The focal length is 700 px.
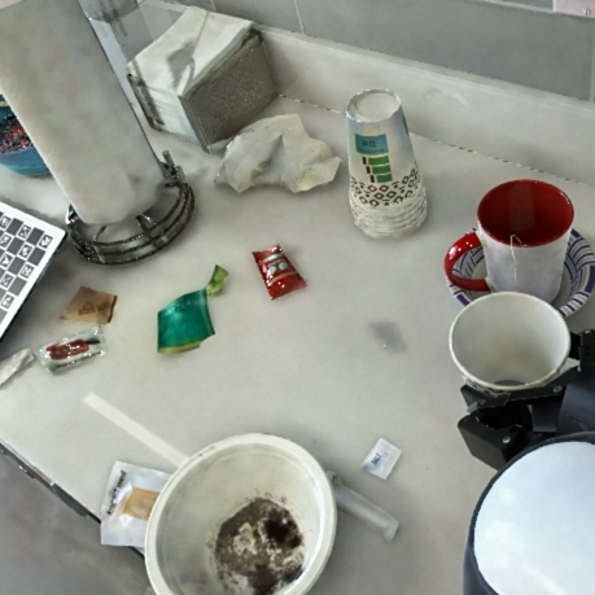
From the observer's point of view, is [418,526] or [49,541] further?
[49,541]

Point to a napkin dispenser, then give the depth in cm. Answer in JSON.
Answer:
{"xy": [184, 93], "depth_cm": 90.8}

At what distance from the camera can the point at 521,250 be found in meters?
0.614

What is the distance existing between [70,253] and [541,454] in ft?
2.536

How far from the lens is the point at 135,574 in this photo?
1.549 metres

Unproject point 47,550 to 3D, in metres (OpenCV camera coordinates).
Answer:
(-0.552, 0.560, 1.637)

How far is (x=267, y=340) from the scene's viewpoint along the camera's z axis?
2.485 ft

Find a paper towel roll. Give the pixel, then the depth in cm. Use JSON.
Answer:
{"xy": [96, 174], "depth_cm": 80.9}

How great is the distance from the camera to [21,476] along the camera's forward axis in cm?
177.6

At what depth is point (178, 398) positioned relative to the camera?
0.738 m

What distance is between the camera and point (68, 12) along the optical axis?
0.705 metres

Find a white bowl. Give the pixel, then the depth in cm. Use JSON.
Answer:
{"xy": [227, 534], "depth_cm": 63.1}

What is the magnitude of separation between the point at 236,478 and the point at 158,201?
439mm

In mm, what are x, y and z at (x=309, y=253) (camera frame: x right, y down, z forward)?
(15, -53, 823)

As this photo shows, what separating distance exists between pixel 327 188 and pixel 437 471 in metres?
0.405

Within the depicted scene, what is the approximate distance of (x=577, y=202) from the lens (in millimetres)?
774

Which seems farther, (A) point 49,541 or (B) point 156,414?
(A) point 49,541

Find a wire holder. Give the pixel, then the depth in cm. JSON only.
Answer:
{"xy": [184, 187], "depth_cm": 92.0}

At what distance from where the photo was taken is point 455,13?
746 mm

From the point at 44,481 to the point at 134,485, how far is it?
0.511 feet

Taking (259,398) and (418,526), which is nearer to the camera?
(418,526)
